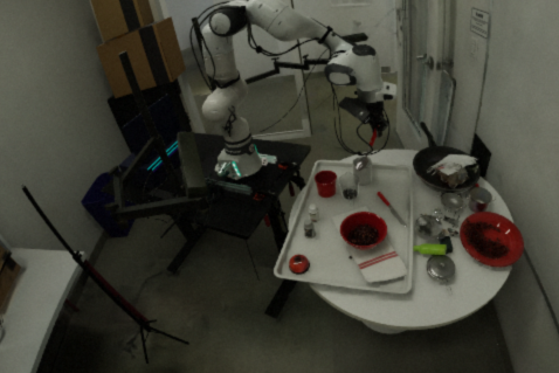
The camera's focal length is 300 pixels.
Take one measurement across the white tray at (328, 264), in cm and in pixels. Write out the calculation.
True size: about 45.2 cm
Edges: (293, 217), (413, 230)
Apparent size = sqrt((413 - 293)^2 + (230 - 217)^2) = 121 px
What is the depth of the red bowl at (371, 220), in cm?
105.0
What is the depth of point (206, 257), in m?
2.00
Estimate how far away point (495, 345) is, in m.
1.24
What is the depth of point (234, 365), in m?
1.40
